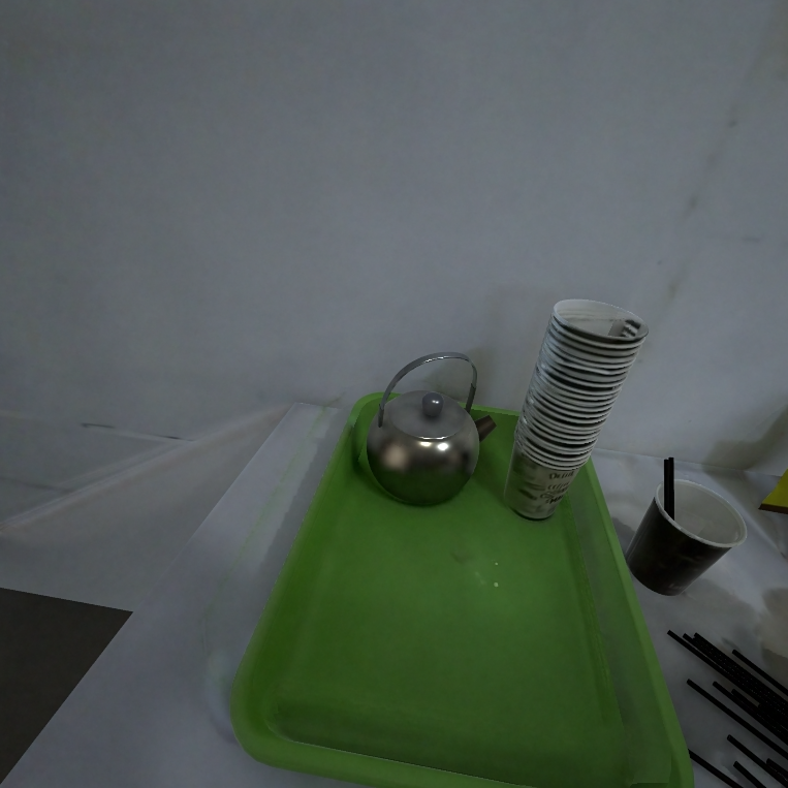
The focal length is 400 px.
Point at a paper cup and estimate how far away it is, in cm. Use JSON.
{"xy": [696, 544], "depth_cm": 31.9}
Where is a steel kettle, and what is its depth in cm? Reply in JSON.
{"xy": [410, 479], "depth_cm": 38.3}
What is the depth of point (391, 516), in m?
0.41
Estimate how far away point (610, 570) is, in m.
0.34
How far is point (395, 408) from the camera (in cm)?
41.1
